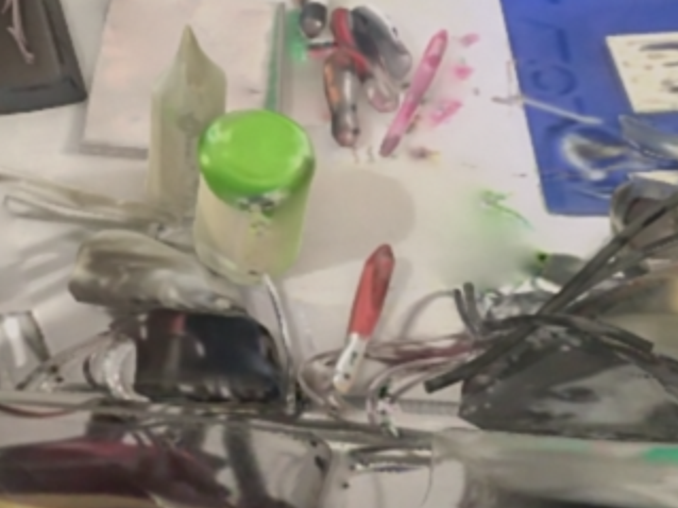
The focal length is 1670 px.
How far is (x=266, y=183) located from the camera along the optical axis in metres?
1.114

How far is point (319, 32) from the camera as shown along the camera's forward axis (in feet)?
4.478

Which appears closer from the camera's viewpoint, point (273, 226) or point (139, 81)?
point (273, 226)

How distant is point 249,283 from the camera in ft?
3.836

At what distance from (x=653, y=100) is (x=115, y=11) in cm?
43.5

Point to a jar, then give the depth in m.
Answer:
(256, 200), 1.108 m

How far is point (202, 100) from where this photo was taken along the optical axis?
45.03 inches

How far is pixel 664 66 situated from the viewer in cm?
136.6

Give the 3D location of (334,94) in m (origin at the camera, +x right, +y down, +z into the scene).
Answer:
(-0.004, -0.123, 1.298)

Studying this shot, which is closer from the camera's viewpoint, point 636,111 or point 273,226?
point 273,226

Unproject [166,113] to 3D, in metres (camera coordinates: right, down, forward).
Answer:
(-0.118, -0.096, 1.146)

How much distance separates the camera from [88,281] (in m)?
1.145

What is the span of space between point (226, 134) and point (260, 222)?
0.066 metres

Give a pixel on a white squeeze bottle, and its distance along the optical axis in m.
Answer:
(171, 128), 1.154 m

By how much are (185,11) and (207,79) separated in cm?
23.9

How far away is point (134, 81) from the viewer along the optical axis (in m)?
1.300

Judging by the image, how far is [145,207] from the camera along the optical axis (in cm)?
120.9

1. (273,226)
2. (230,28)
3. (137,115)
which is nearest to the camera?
(273,226)

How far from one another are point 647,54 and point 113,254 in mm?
490
